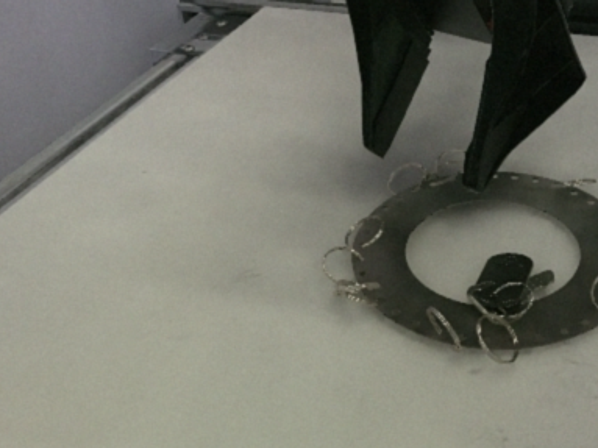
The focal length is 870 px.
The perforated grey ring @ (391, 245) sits 45.3cm from the camera.
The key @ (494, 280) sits 41.5cm from the camera.
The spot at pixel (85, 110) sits 71.5cm from the camera.
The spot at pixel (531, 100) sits 44.9cm from the camera.
